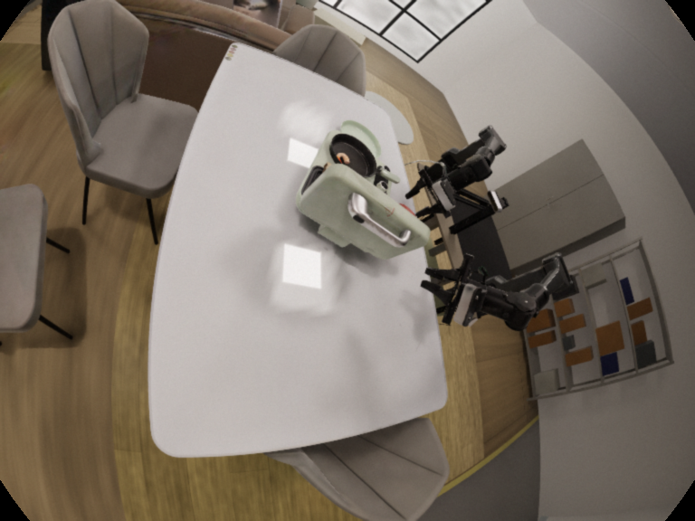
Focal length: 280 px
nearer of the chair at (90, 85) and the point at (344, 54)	chair at (90, 85)
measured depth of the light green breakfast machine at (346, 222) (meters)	0.578
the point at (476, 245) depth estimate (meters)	1.304
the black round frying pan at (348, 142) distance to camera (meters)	0.830
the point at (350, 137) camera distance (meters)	0.816
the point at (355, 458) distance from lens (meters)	0.593
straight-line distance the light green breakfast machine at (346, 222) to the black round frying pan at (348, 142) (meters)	0.385
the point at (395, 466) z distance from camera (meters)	0.543
